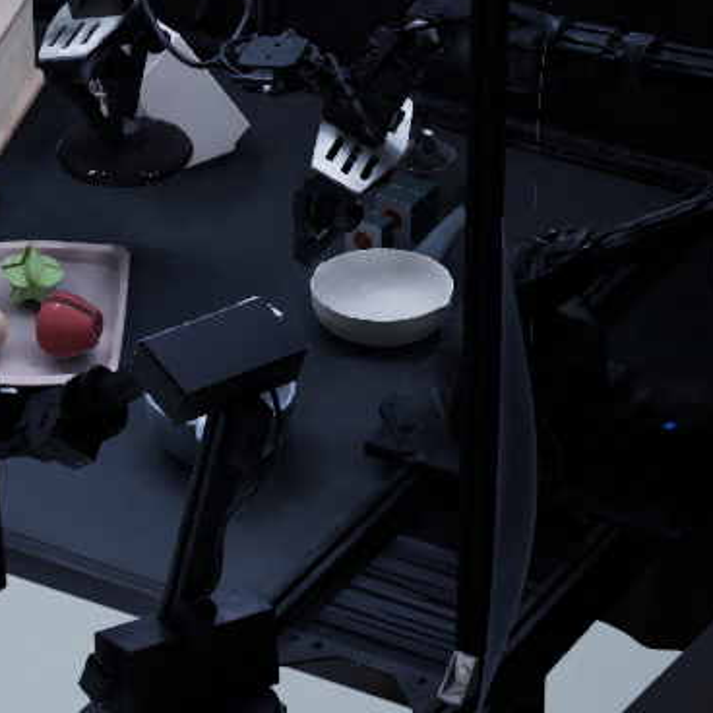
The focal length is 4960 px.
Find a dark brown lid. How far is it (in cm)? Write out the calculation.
Location: (99, 161)
Endpoints: (56, 160), (193, 144)
Apparent span = √((193 - 56)² + (160 - 144)²) = 138 px
Actual span ≈ 11.4 cm
Distance from the camera = focal length · actual span / apparent span = 4960 · 11.4 / 138 = 409.7 cm
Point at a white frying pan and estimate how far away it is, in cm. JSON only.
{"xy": [357, 281], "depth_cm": 409.7}
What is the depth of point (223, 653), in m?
3.440
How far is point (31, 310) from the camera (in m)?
4.082
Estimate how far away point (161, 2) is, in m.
3.984
